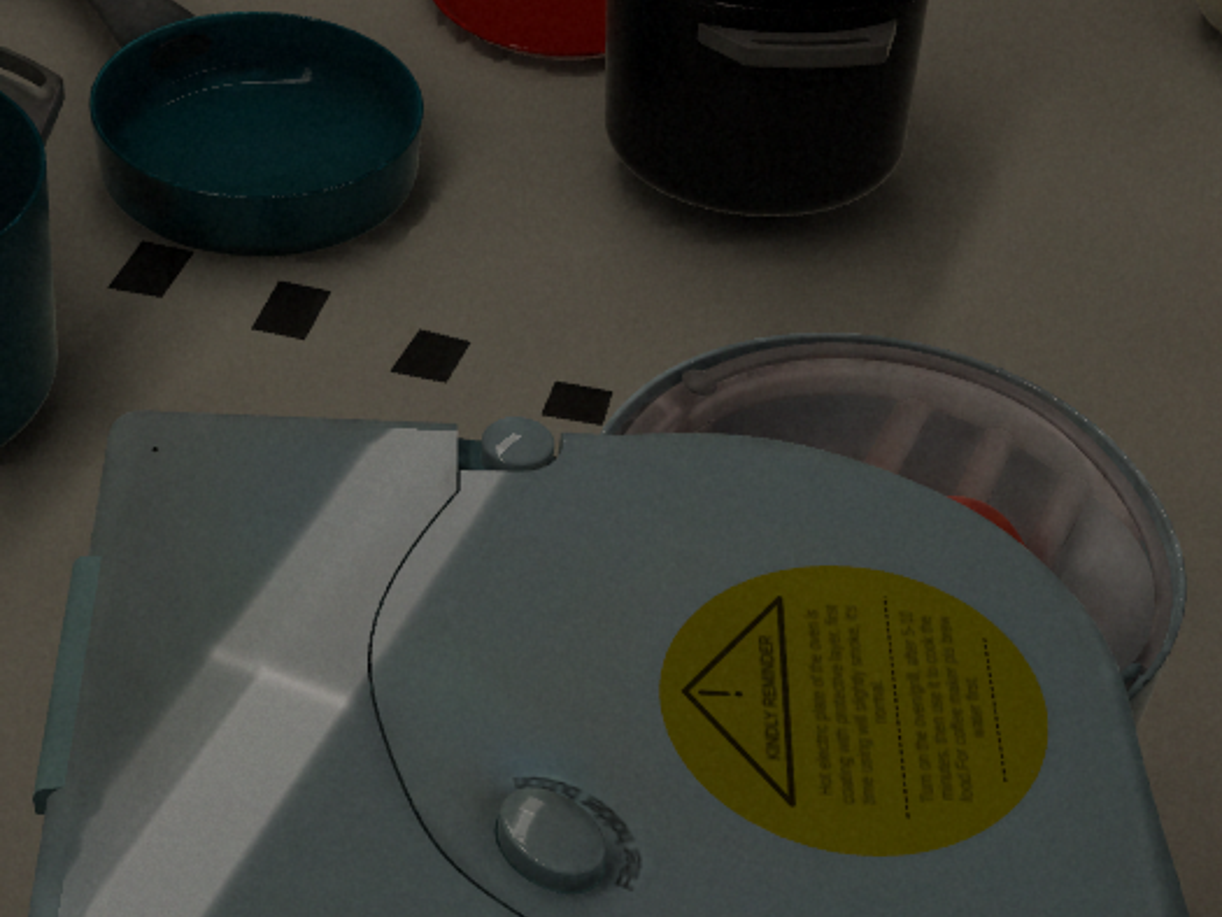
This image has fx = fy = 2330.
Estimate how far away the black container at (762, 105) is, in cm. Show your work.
Physical size ~ 10.8 cm
Edges: (605, 1), (919, 58)
Apparent size = sqrt((919 - 605)**2 + (58 - 1)**2) = 319 px
Depth = focal length * physical size / apparent size = 2330 * 10.8 / 319 = 78.9 cm
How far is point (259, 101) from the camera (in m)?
0.837
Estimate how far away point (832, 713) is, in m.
0.386
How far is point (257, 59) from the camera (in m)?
0.845
